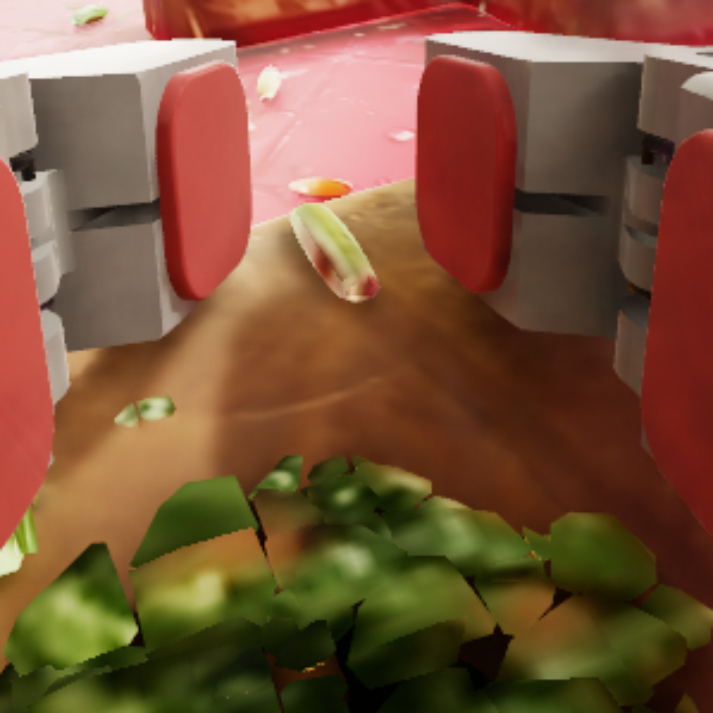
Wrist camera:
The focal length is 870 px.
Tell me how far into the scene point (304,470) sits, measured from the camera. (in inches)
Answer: 4.6
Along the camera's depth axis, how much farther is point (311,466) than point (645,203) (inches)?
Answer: 0.9
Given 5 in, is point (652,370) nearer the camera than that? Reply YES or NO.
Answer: YES
